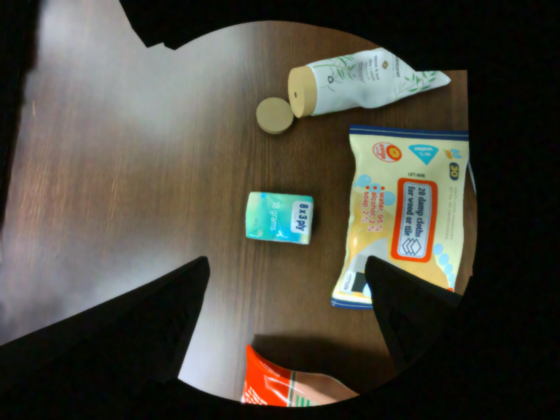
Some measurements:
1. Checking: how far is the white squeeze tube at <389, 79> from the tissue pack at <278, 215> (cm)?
Approx. 21.2 cm
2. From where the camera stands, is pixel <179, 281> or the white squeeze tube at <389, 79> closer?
Pixel <179, 281>
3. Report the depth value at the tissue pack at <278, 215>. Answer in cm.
Approx. 18.6 cm
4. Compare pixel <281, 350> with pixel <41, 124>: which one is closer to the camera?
Pixel <281, 350>
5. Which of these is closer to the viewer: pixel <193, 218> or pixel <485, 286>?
Pixel <485, 286>
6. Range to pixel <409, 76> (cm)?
Approx. 20.6 cm
